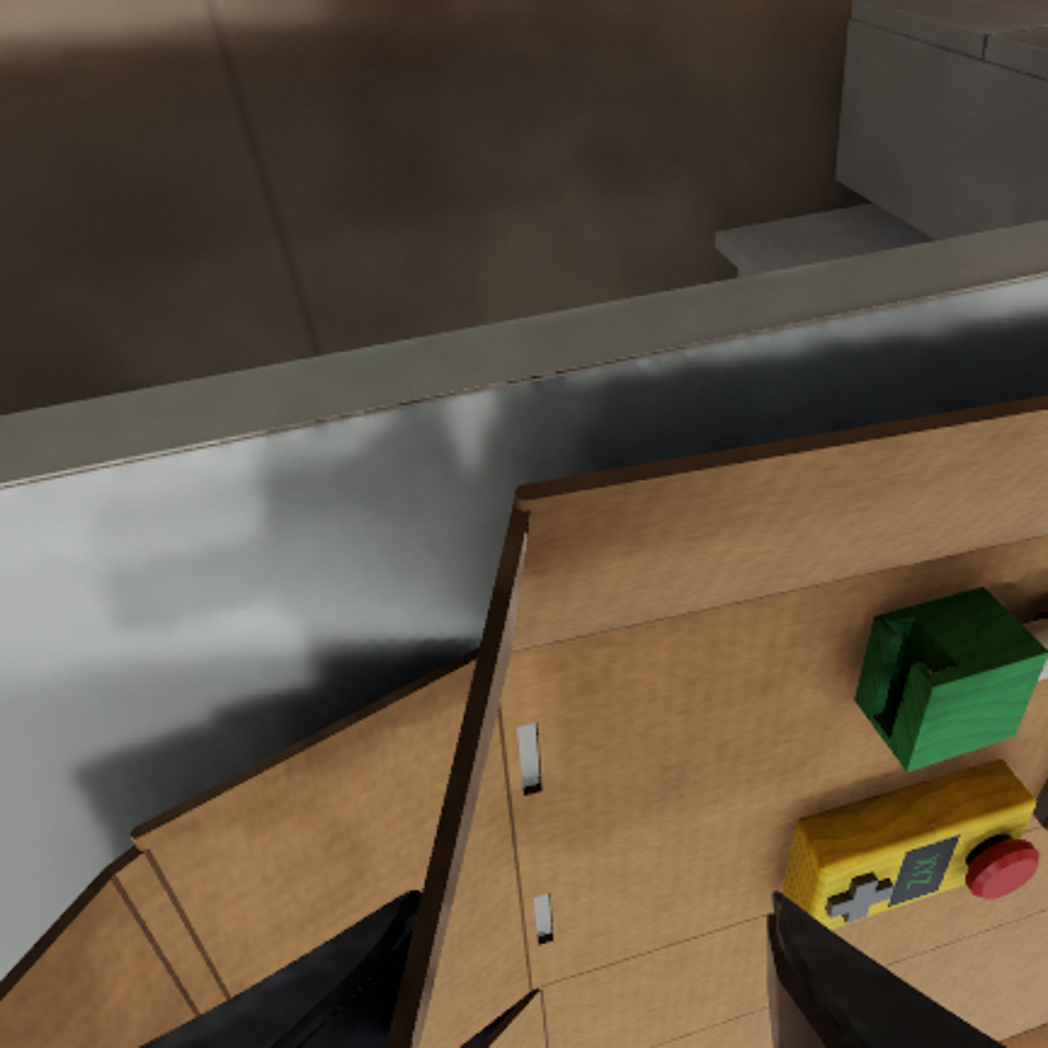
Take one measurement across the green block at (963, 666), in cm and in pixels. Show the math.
Physical span ≈ 3.7 cm
Edge pixels: (941, 599), (989, 744)
Span in the image = √((989 − 941)² + (744 − 599)²) = 153 px
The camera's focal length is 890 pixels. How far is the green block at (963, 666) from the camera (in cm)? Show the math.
Distance = focal length × physical span ÷ span in the image = 890 × 3.7 ÷ 153 = 21.5 cm
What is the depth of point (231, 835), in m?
0.158
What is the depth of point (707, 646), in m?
0.200
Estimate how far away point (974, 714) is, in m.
0.207
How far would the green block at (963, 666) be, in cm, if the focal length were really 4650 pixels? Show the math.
Distance = focal length × physical span ÷ span in the image = 4650 × 3.7 ÷ 153 = 112.5 cm
